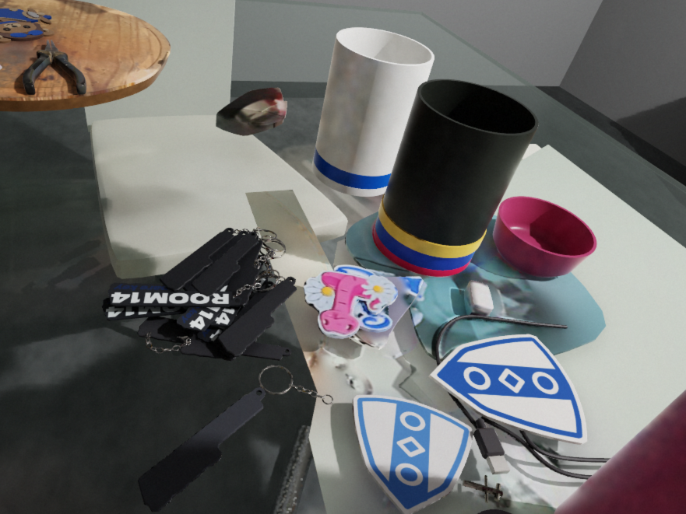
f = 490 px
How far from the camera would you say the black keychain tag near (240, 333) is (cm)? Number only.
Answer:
35.6
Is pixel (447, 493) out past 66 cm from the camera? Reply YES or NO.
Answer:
NO.
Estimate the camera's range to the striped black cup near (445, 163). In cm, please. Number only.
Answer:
39.8
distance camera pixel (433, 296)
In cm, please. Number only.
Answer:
45.0
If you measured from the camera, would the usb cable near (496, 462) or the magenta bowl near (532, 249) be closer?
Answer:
usb cable
